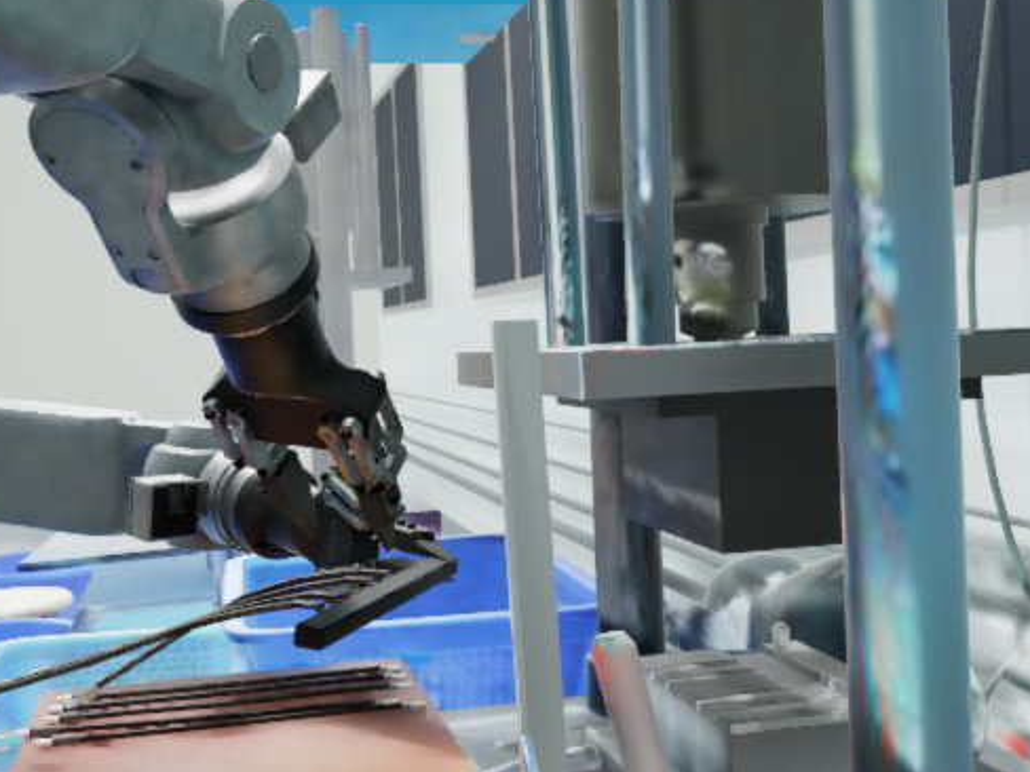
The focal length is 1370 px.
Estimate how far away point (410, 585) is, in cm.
76.3
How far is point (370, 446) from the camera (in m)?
0.693
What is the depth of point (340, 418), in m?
0.656
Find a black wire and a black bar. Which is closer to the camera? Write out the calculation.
Black wire: at (174, 728), depth ≈ 86.8 cm
Black bar: at (315, 627), depth ≈ 65.7 cm
Depths: 65.7 < 86.8
Answer: black bar
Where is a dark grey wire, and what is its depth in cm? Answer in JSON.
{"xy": [83, 663], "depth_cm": 75.6}
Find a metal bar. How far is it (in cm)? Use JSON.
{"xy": [524, 351], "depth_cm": 51.6}
